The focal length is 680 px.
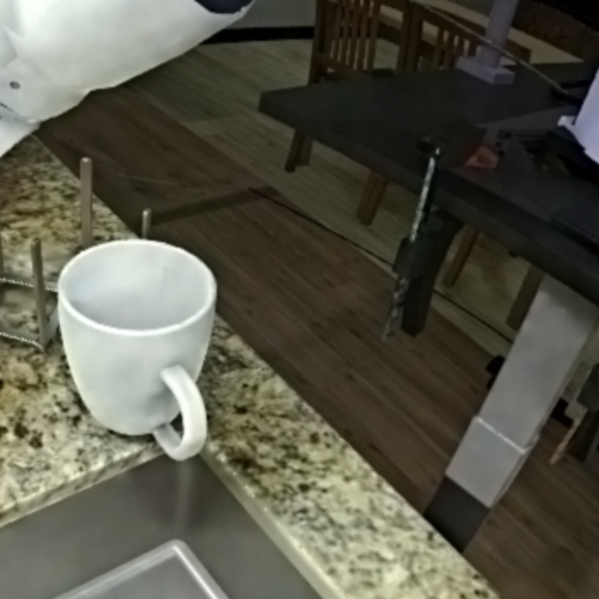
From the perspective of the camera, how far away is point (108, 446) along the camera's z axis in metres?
0.428

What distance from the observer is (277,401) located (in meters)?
0.491

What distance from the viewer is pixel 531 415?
690mm

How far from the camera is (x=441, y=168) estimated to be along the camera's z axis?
1.798 feet

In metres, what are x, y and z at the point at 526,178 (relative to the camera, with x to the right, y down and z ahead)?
(0.212, -0.117, 0.606)

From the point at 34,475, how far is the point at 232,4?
12.04 inches

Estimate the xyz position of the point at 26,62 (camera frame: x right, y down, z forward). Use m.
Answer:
(-0.116, -0.105, 0.265)

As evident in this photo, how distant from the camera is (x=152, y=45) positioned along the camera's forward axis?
0.252 m

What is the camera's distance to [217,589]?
0.512m

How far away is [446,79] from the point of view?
889mm

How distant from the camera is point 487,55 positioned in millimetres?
936
